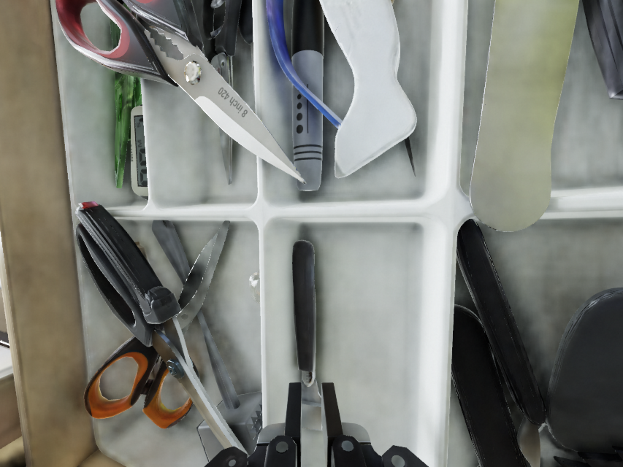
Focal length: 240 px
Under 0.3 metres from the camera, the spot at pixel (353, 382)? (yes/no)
yes
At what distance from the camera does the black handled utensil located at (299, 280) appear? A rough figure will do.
In this image, the depth of the black handled utensil located at (299, 280) is roughly 0.17 metres.
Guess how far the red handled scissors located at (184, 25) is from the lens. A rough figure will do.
The red handled scissors located at (184, 25) appears at a camera distance of 0.13 metres.
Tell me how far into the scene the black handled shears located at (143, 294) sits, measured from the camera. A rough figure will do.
In this image, the depth of the black handled shears located at (143, 294) is roughly 0.16 metres.
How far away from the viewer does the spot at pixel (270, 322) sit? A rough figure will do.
The spot at pixel (270, 322) lies at roughly 0.15 metres from the camera.
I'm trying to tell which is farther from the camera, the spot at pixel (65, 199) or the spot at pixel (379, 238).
Of the pair the spot at pixel (65, 199) and the spot at pixel (379, 238), the one farther out is the spot at pixel (65, 199).
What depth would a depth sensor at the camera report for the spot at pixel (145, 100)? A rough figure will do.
Along the camera's viewing axis, the spot at pixel (145, 100) is 0.16 metres out.
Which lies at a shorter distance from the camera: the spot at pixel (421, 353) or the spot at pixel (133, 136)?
In the depth comparison of the spot at pixel (421, 353) and the spot at pixel (133, 136), the closer one is the spot at pixel (421, 353).
